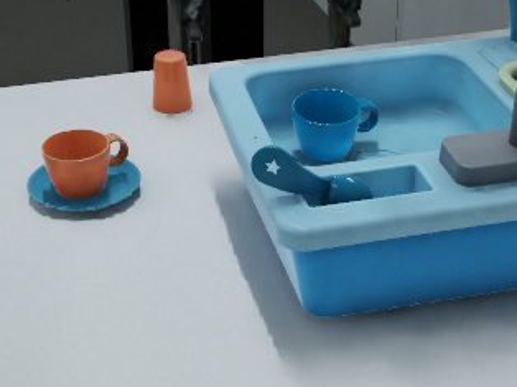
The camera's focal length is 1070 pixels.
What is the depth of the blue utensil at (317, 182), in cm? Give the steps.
Real size: about 8.3 cm
Edges: (252, 157), (362, 200)
Size in pixels = sqrt((362 - 252)^2 + (200 - 157)^2) = 118 px
Depth = focal length * real size / size in pixels = 1070 * 8.3 / 118 = 75.3 cm
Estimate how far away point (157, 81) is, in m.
1.05
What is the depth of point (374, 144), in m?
0.93
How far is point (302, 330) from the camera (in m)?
0.78
